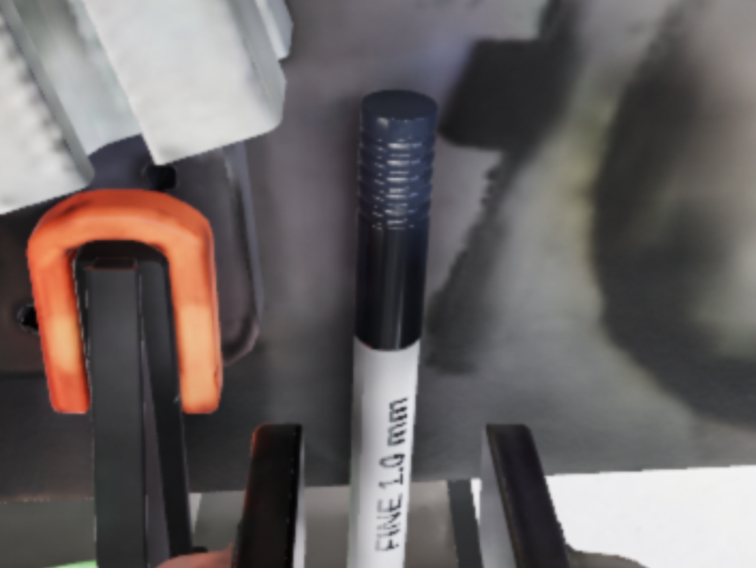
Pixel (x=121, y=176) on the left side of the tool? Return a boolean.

true

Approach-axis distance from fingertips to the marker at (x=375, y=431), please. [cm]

2.8 centimetres

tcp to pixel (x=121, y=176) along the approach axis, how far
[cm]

2.3 centimetres

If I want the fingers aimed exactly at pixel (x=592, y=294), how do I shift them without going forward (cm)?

right by 3.8 centimetres, up by 1.0 centimetres

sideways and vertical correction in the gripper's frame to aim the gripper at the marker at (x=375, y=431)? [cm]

left by 0.2 centimetres, down by 1.3 centimetres

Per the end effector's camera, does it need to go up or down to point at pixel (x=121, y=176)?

up

